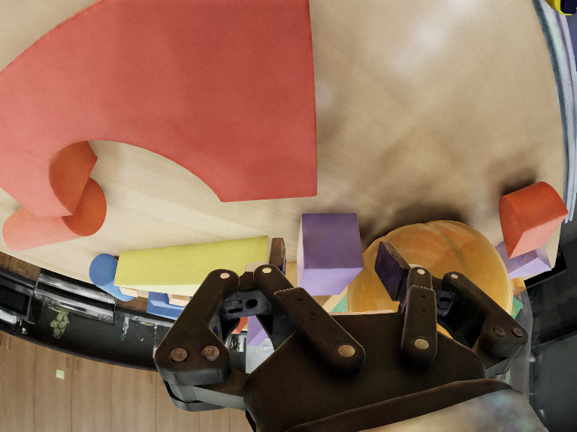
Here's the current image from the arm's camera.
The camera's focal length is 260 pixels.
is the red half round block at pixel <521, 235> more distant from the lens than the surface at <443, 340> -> yes
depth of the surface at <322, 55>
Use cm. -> 8.0 cm
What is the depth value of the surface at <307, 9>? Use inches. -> 1.5 in
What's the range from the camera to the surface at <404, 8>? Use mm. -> 61 mm
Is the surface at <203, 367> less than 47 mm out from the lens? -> no
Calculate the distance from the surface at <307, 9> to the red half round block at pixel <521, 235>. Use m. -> 0.171 m
